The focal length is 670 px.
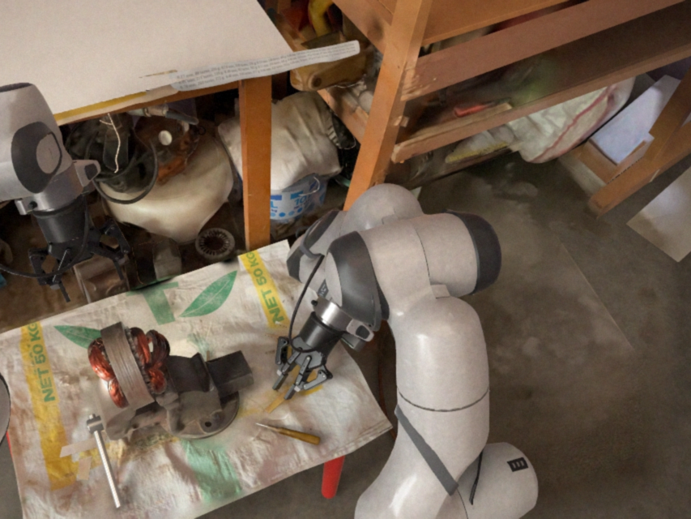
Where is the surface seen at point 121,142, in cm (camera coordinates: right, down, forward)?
(-47.3, -24.7, 140.8)

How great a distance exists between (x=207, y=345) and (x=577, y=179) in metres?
1.459

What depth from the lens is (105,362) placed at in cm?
108.4

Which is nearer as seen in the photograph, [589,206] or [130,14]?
[130,14]

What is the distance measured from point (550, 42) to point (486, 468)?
3.239 feet

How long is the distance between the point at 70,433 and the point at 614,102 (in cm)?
183.6

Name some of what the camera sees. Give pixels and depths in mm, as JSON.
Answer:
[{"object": "bench vise", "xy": [211, 393], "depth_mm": 1266}, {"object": "motor stator", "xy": [138, 378], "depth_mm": 1087}]

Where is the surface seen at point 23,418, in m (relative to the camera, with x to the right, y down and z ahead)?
(-0.623, 0.306, 1.285)

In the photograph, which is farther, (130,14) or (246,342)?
(246,342)

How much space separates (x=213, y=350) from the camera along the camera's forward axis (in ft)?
4.676

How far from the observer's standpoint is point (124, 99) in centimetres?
116.8

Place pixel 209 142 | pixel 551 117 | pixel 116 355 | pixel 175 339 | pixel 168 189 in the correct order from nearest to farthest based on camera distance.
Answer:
pixel 116 355, pixel 175 339, pixel 168 189, pixel 209 142, pixel 551 117

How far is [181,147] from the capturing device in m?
1.606

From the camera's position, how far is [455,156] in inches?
80.91

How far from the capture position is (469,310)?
762mm

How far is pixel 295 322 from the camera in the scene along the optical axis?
1.490m

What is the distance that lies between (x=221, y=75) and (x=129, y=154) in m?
0.416

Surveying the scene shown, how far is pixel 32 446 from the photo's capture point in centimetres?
125.1
